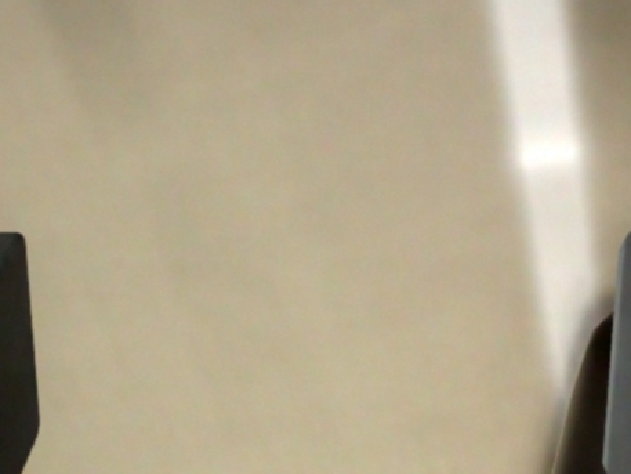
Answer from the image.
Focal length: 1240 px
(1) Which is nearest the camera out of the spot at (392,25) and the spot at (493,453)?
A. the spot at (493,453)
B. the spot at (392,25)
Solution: B. the spot at (392,25)
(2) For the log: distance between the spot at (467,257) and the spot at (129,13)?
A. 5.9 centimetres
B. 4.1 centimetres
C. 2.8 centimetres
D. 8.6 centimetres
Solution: B. 4.1 centimetres
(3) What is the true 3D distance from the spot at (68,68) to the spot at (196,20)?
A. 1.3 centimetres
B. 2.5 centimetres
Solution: A. 1.3 centimetres
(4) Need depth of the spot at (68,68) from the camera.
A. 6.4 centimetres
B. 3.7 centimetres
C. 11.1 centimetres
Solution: C. 11.1 centimetres
